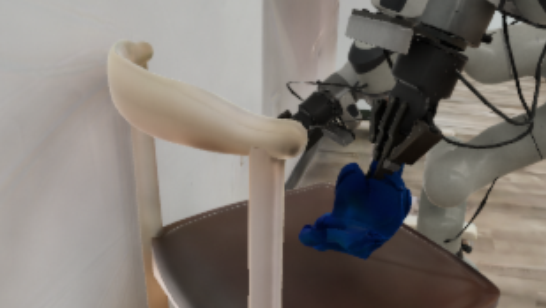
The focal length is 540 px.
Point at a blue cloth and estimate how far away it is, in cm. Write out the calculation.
Position in the image: (371, 204)
Endpoints: (334, 191), (395, 231)
Size in the image = √((395 − 334)² + (231 − 191)²) = 73 px
Actual size ≈ 8.9 cm
Distance = focal length × actual size ÷ size in the image = 540 × 8.9 ÷ 73 = 65.8 cm
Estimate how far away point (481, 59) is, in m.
1.06
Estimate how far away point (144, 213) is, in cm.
73.8
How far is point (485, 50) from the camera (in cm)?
105.8
